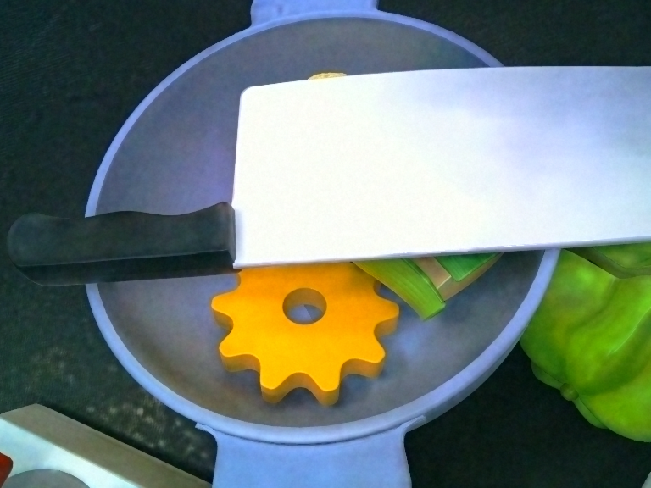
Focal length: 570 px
the cleaver at (428,190) z-depth (cm):
13
viewer distance to the surface at (436,272) (cm):
14
sensor-to-surface at (297,263) distance (cm):
13
farthest of the surface at (404,131) and the surface at (220,122):
surface at (220,122)
the surface at (321,446) z-depth (cm):
11
Euclidean the surface at (370,13)–the cleaver at (428,190) (cm):
6
